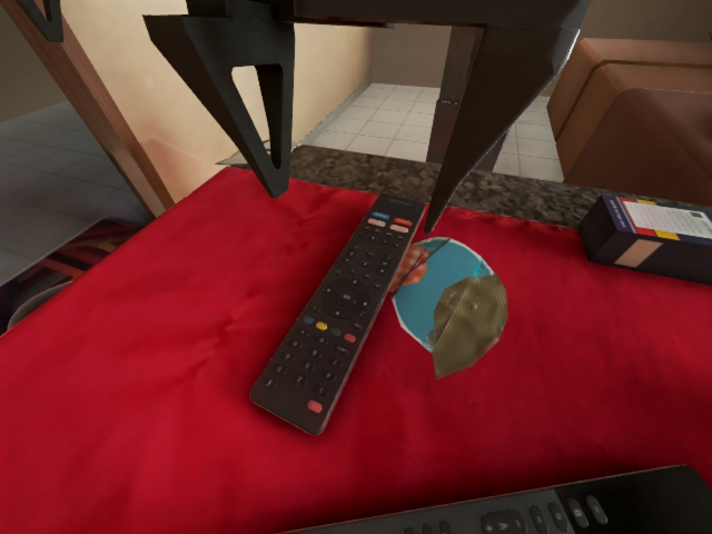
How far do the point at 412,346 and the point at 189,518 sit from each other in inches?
5.72

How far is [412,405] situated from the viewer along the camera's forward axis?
0.16m

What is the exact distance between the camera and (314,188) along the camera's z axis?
31.4cm

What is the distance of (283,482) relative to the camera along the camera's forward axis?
137 mm

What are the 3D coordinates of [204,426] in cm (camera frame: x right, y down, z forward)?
(-8.6, 9.1, 15.3)

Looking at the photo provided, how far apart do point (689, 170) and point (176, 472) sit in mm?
1122

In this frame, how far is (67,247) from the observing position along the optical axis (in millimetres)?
1365

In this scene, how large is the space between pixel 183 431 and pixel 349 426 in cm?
9.4

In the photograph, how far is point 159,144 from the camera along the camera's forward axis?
3.382 ft

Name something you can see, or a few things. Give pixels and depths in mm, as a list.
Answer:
- long black remote [286,378]: 160 mm

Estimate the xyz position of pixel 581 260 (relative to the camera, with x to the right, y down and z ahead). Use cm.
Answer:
(19.4, -0.5, 23.2)

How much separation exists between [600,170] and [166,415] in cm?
146.9

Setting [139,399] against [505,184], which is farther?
[505,184]

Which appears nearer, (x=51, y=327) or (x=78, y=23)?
(x=51, y=327)

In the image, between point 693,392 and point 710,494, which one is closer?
point 710,494

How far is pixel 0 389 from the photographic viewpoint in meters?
0.17

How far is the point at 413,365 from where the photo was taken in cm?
17.5

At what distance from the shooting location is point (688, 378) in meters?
0.17
